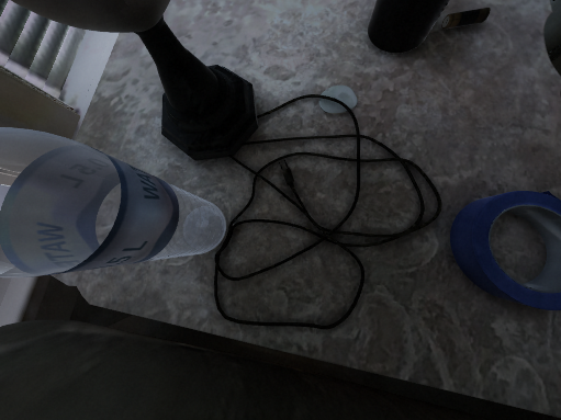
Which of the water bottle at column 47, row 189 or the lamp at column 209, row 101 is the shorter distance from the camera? water bottle
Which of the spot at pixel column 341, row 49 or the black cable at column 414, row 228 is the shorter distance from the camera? black cable at column 414, row 228
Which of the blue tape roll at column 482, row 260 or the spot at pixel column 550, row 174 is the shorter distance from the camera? blue tape roll at column 482, row 260
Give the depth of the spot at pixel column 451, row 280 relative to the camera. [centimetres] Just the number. 18.0
